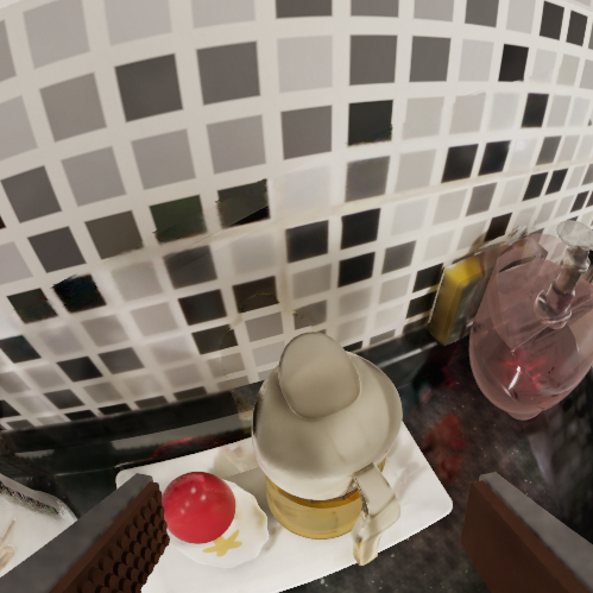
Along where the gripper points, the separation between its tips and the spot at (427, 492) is 172 millimeters.
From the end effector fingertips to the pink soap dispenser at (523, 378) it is 201 millimeters.
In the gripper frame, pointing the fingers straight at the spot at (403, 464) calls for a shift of 75 millimeters right and 91 millimeters down.
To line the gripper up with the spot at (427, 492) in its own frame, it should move 91 millimeters right and 110 millimeters down.
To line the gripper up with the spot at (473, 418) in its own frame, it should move 150 millimeters right and 68 millimeters down.
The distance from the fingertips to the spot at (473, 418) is 277 millimeters.
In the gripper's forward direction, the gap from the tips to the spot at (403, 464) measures 193 millimeters.
